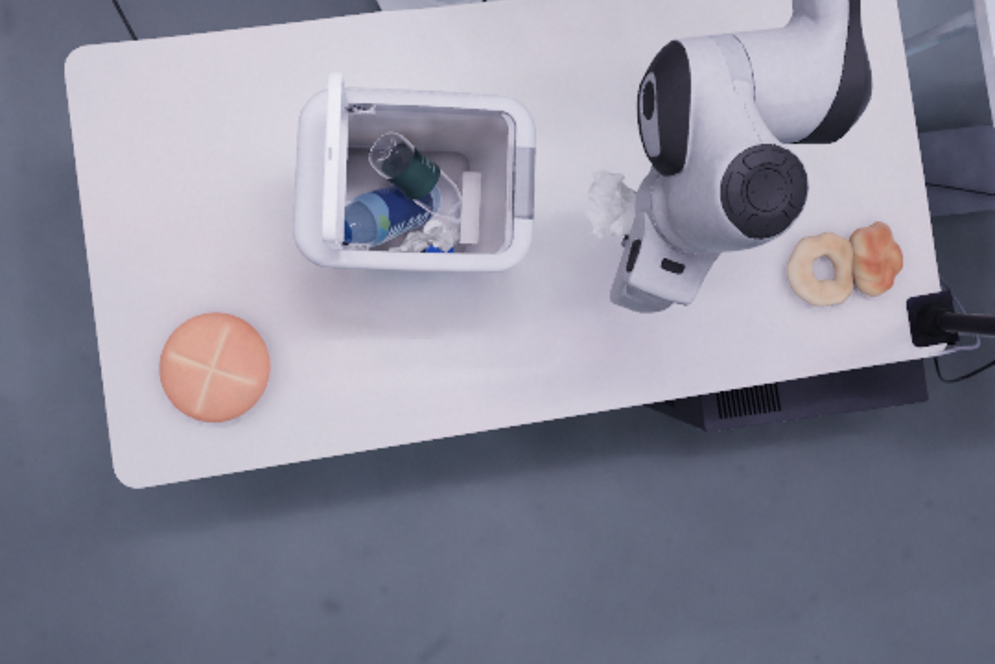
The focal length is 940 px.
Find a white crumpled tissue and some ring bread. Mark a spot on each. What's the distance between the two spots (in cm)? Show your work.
White crumpled tissue: at (596, 194), depth: about 98.5 cm
Ring bread: at (798, 266), depth: about 135.0 cm
Offset in the image plane: about 37.5 cm
Depth offset = 135.0 - 98.5 = 36.5 cm
Distance = sqrt(offset in the image plane^2 + depth offset^2) = sqrt(37.5^2 + 36.5^2) = 52.3 cm
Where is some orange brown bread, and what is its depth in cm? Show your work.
Pixel: (877, 279)
Edges: (873, 223), (881, 294)
Apparent size = sqrt((881 - 873)^2 + (294 - 223)^2) = 71 px
True size: about 10.3 cm
Depth = focal length * true size / apparent size = 940 * 10.3 / 71 = 136.4 cm
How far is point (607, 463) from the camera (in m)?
2.102
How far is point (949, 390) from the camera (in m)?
2.168
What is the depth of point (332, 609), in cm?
204.5
